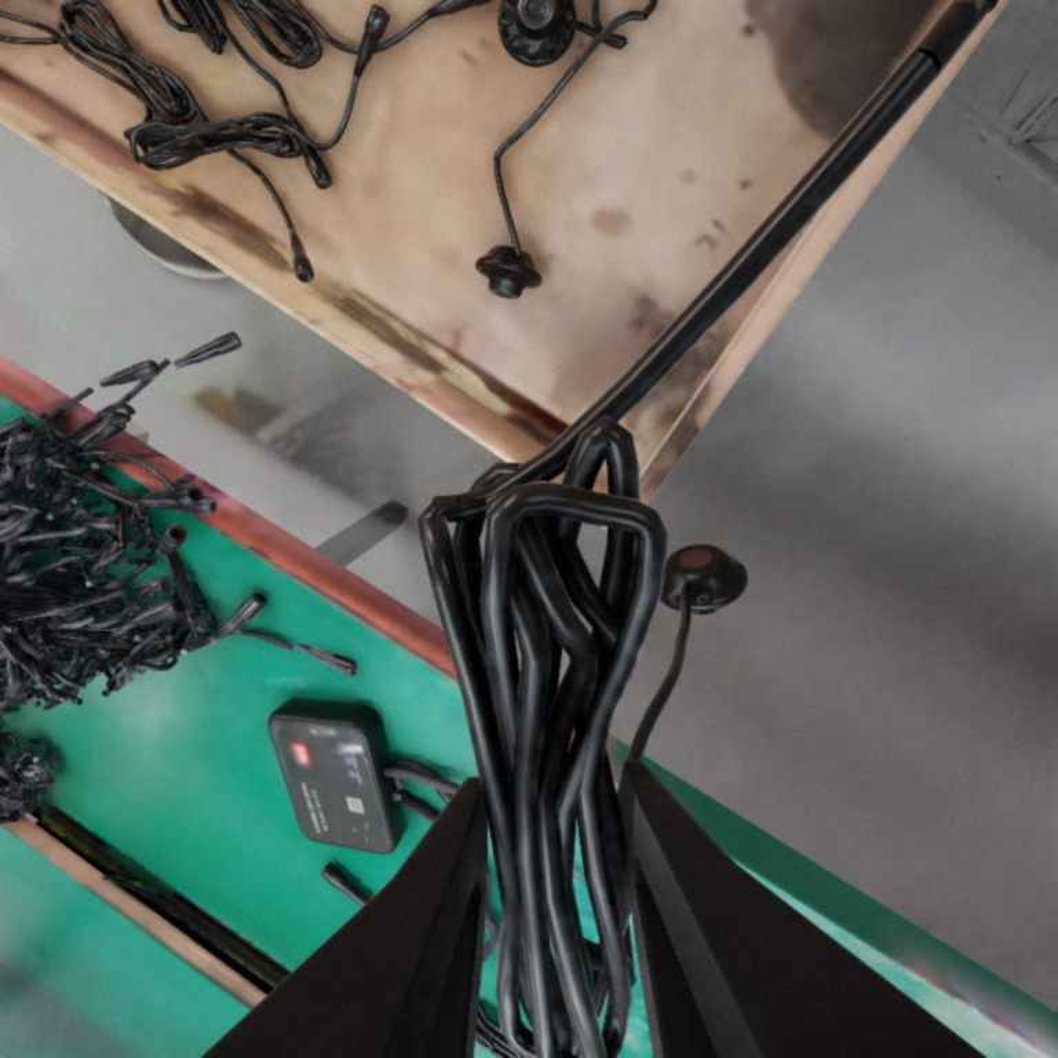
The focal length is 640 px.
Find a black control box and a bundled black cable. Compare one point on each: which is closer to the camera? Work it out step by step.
Black control box: at (321, 751), depth ≈ 39.5 cm
Bundled black cable: at (547, 781), depth ≈ 9.3 cm
Comparison: 9.3 < 39.5
Answer: bundled black cable
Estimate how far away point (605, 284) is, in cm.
38.3
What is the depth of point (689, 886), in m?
0.068
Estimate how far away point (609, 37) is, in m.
0.332
